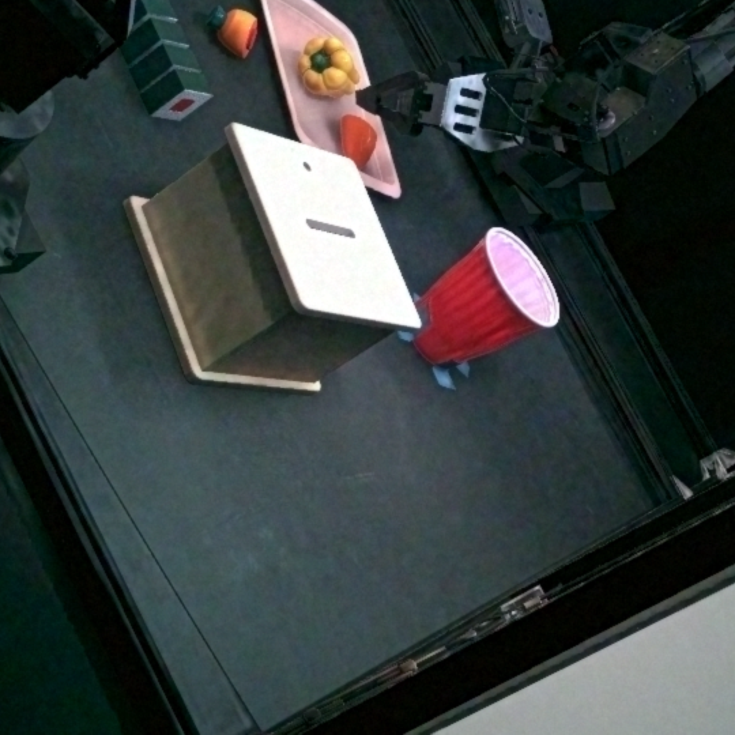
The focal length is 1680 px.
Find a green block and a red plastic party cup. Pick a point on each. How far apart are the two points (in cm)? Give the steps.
Green block: at (161, 56), depth ≈ 129.1 cm
Red plastic party cup: at (475, 305), depth ≈ 142.2 cm
Gap across the image ≈ 30.6 cm
Depth gap = 142.2 − 129.1 = 13.1 cm
Total distance = √(gap across the image² + depth gap²) = √(30.6² + 13.1²) = 33.3 cm
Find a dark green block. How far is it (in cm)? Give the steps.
Position in the image: (183, 98)
Edge pixels: (149, 114), (203, 74)
Apparent size = √((203 − 149)² + (114 − 74)²) = 67 px
Actual size ≈ 5.4 cm
Depth = focal length × actual size ÷ apparent size = 1680 × 5.4 ÷ 67 = 135.4 cm
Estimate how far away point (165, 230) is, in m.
1.19
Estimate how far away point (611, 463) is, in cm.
168.8
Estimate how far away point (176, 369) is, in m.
1.16
